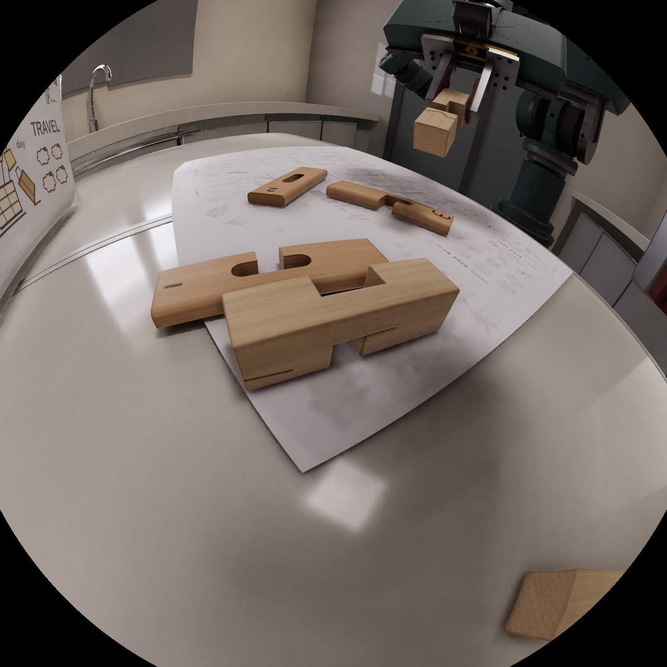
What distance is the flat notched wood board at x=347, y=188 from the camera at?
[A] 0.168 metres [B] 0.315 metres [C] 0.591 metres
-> [A] 0.168 metres
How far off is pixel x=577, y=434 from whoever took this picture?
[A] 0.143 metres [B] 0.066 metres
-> [B] 0.066 metres
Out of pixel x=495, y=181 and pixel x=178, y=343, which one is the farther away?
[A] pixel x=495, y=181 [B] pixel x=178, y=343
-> [A] pixel x=495, y=181
